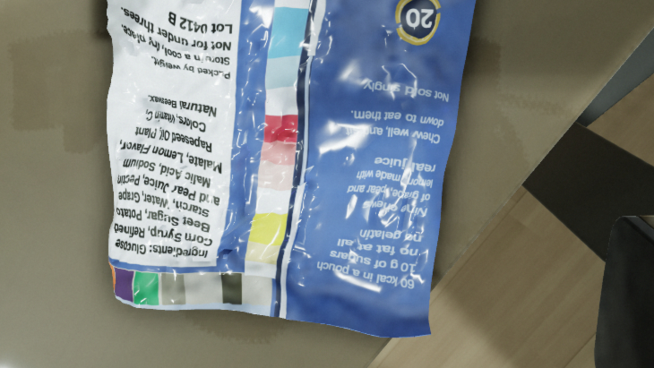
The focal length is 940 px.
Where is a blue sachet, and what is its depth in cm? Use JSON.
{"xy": [214, 141], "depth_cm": 16.5}
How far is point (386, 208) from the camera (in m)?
0.17
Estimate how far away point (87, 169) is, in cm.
18.0
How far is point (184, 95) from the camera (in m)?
0.17
